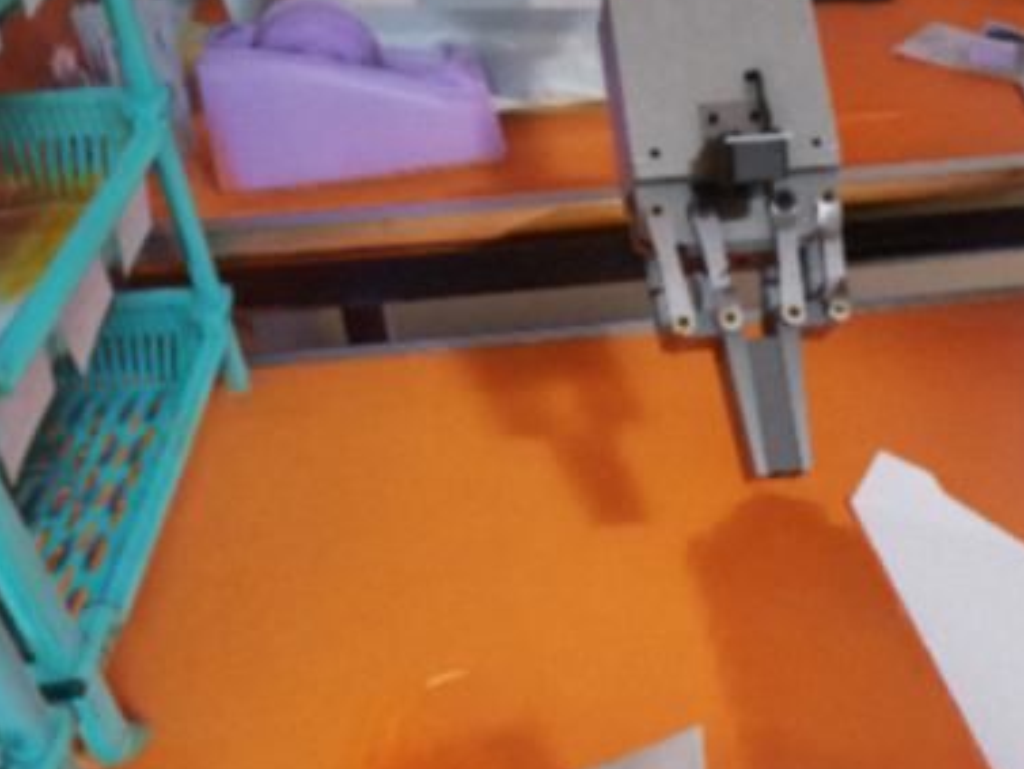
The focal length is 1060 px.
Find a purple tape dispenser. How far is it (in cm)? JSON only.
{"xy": [289, 129], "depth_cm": 69.9}
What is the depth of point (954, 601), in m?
0.414
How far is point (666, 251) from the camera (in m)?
0.432
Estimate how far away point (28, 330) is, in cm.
41.6
